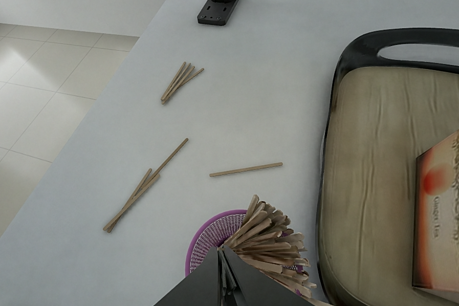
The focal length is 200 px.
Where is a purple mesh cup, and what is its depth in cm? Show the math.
Position in the image: (230, 213)
Edge pixels: (185, 260), (238, 209)
Apparent span = sqrt((238 - 185)^2 + (260 - 209)^2) = 74 px
True span: about 6.1 cm
Depth = focal length * true span / apparent span = 200 * 6.1 / 74 = 16.5 cm
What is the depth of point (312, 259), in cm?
24.5
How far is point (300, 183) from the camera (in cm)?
28.6
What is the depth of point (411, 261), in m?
0.23
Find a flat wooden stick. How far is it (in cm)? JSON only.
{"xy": [268, 266], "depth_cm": 17.0}
